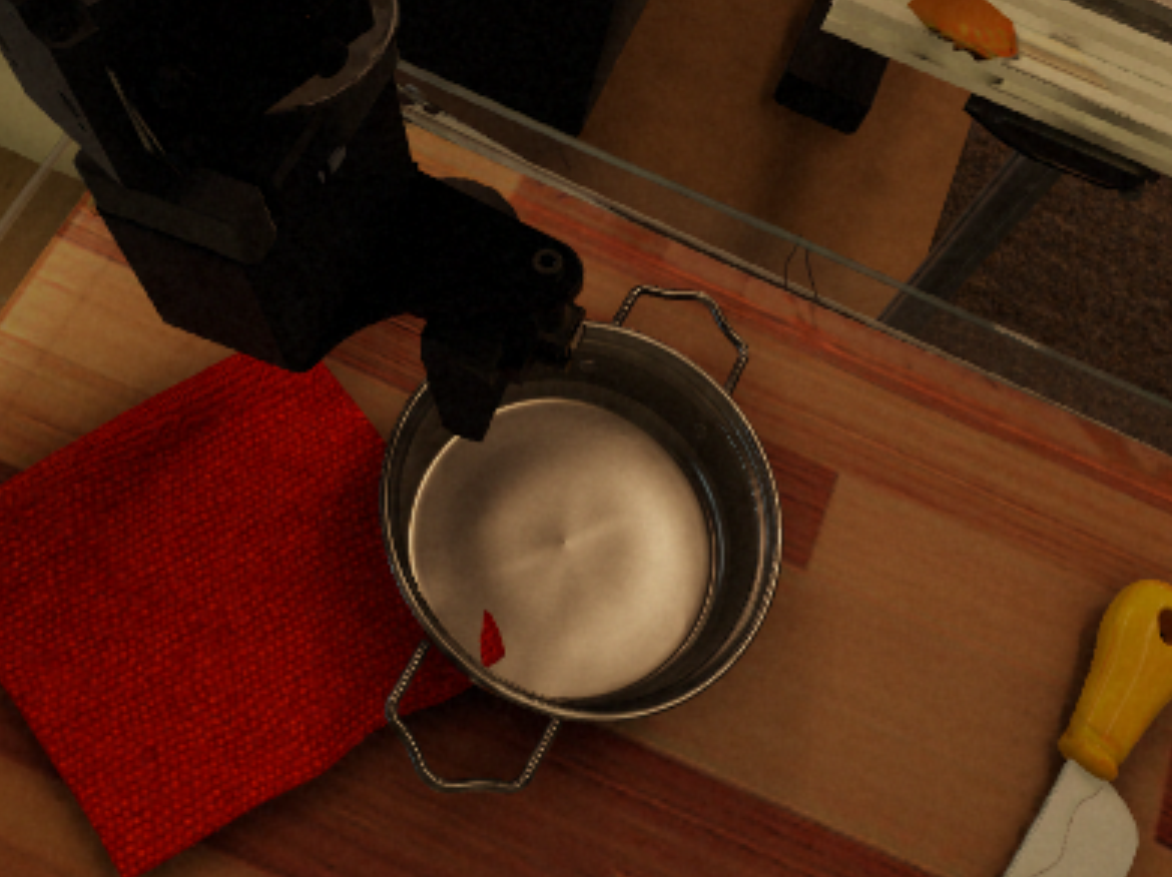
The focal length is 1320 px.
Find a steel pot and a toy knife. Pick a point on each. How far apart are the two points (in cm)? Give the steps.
Steel pot: at (647, 557), depth ≈ 33.8 cm
Toy knife: at (1068, 863), depth ≈ 32.4 cm
Gap in the image plane ≈ 12.6 cm
Depth gap = 33.8 − 32.4 = 1.4 cm
Straight-line distance = √(gap in the image plane² + depth gap²) = √(12.6² + 1.4²) = 12.7 cm
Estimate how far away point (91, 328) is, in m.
0.341
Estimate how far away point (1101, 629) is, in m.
0.349
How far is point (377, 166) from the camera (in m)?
0.225
